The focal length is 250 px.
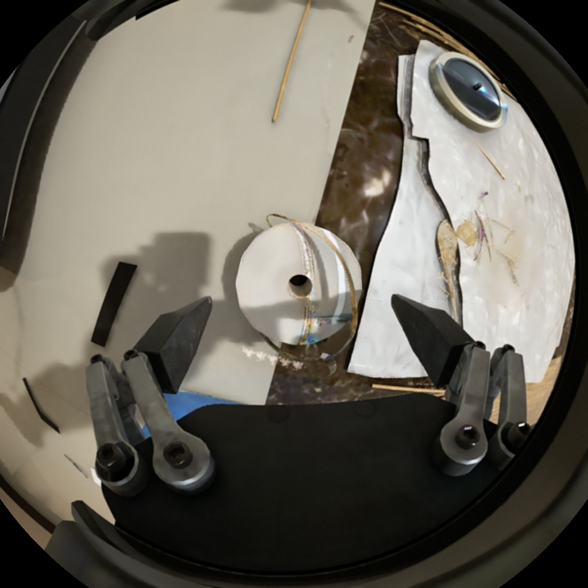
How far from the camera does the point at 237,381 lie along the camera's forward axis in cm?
21.2

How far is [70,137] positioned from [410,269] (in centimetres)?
38.0

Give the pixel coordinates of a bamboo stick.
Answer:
[283,80]

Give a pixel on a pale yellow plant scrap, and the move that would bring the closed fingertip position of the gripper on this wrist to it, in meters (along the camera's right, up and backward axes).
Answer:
(465, 228), offset (0.145, 0.055, -0.033)

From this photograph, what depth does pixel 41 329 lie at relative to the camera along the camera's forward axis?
20.1 centimetres

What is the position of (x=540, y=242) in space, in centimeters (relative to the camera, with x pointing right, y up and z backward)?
(28.6, 6.0, -18.0)

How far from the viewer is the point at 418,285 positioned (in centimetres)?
19.0

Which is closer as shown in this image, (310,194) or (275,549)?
(275,549)

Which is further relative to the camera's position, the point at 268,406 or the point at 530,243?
the point at 530,243

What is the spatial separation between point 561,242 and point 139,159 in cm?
48.7

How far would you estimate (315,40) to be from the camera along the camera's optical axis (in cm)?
14.3

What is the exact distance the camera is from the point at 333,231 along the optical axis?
18.5 cm

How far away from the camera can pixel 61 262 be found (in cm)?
18.4

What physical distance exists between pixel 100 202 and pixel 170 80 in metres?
0.14

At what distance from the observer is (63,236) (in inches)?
7.00

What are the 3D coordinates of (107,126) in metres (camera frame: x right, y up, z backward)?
(-0.186, 0.168, -0.155)

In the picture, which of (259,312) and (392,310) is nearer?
(259,312)

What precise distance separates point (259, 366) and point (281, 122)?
0.21 meters

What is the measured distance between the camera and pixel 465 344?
73 millimetres

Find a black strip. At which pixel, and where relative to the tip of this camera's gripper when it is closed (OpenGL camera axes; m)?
(112,305), offset (-0.178, -0.013, -0.051)
